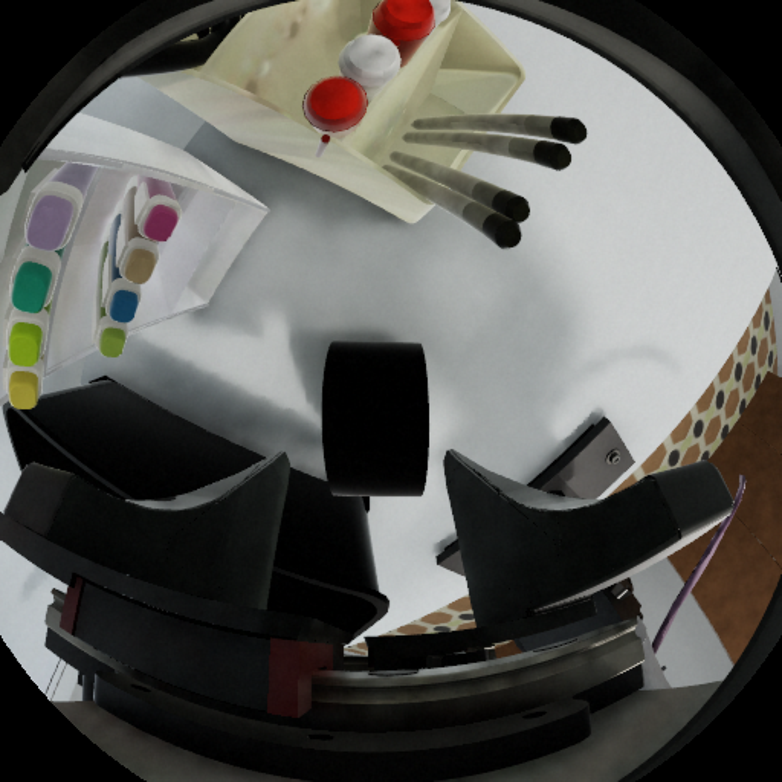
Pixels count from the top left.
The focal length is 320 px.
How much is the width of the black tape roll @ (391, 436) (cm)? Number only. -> 4.7
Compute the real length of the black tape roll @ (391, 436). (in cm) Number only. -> 7.9
